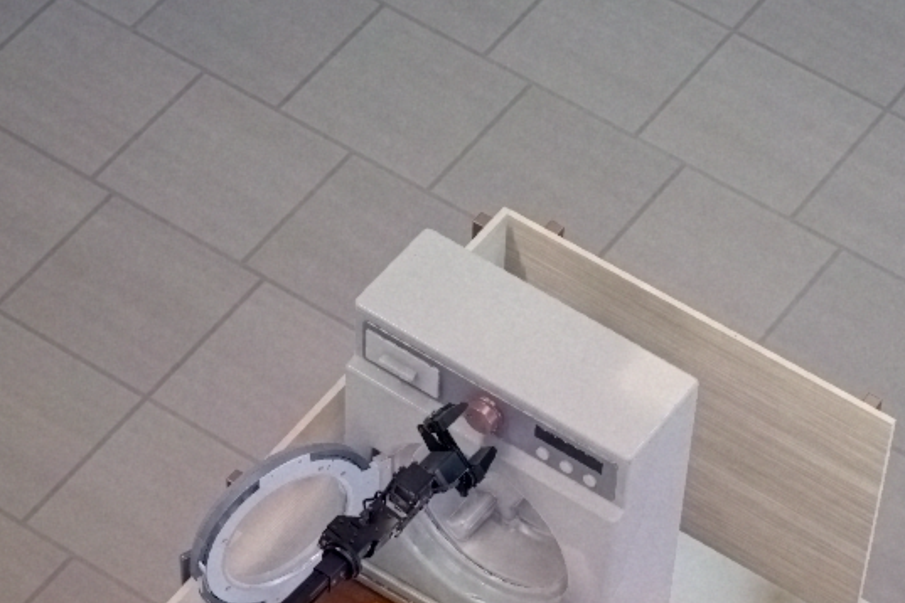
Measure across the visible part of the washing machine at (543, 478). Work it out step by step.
Real size ≈ 44.5 cm
Opposite edges: (345, 367), (675, 553)
Size in the image = √((675 - 345)² + (553 - 367)²) = 379 px
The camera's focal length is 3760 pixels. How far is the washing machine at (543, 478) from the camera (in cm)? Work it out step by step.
Depth = focal length × real size / size in the image = 3760 × 44.5 / 379 = 441.5 cm
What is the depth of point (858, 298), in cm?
602.8
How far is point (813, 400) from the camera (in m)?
4.457
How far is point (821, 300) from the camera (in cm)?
602.3
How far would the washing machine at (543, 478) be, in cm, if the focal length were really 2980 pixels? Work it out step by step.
Depth = focal length × real size / size in the image = 2980 × 44.5 / 379 = 349.9 cm
